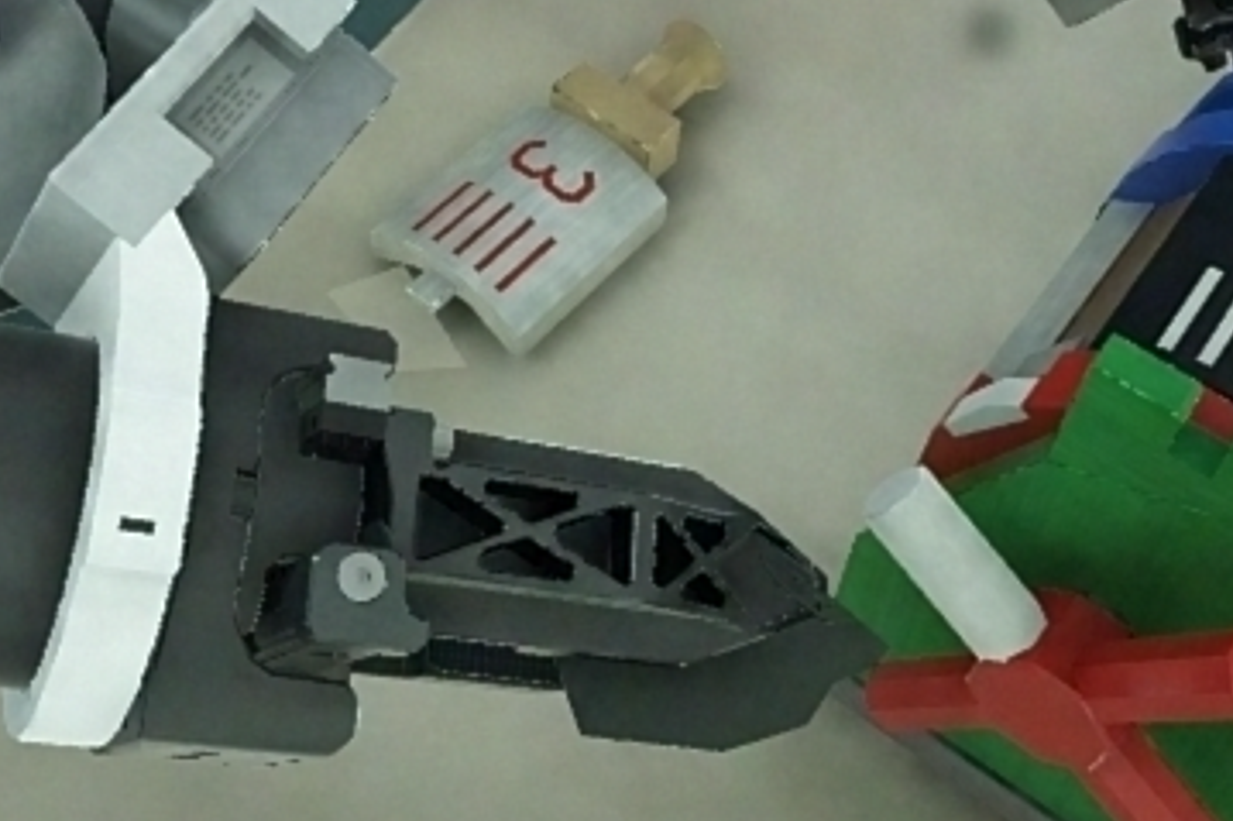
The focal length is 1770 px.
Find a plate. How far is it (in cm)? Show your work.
Position in the image: (554, 173)
Edges: (457, 160), (584, 295)
Size in the image = sqrt((584 - 457)^2 + (295 - 160)^2) = 185 px
True size ≈ 5.1 cm
Depth = focal length * true size / size in the image = 1770 * 5.1 / 185 = 48.8 cm
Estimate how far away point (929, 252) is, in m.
0.47
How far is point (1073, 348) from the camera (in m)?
0.32
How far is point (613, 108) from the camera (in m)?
0.47
